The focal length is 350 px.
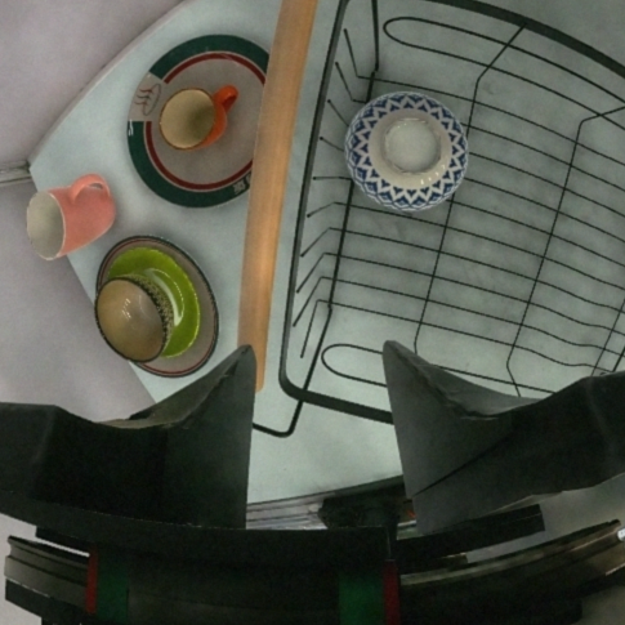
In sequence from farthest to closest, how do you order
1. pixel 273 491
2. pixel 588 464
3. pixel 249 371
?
1. pixel 273 491
2. pixel 249 371
3. pixel 588 464

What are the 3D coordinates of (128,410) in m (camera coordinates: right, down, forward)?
(-0.308, 0.159, 0.512)

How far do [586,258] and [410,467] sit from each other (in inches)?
14.62

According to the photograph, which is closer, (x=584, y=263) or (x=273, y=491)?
(x=584, y=263)

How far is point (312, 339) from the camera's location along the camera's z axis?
0.420m

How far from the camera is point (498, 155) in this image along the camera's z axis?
30.2 cm

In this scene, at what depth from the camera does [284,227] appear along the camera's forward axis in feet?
1.232

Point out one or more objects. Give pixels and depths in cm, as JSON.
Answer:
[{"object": "pink mug", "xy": [77, 226], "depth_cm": 32.8}, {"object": "orange mug", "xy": [192, 117], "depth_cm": 32.7}, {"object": "black dish rack", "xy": [302, 14], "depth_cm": 13.0}, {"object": "bowl", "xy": [134, 299], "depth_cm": 42.3}]

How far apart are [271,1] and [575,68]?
33.8 cm

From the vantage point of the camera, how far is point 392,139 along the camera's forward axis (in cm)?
25.2

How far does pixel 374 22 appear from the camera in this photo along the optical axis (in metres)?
0.202

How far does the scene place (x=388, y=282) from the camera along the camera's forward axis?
377 mm

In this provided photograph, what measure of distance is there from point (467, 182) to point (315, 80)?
0.618ft

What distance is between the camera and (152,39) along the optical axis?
30.9cm

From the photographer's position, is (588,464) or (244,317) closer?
(588,464)

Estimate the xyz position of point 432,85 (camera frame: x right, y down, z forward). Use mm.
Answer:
(118, -231, 289)

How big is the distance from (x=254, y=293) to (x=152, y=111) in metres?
0.312

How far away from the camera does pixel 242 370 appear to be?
0.125 meters
